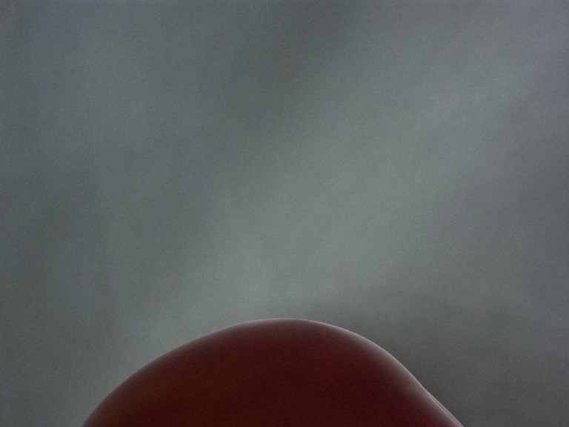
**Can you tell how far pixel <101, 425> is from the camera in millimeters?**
63

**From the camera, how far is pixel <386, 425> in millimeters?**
56

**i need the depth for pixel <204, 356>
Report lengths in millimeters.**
68

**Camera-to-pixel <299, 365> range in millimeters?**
63

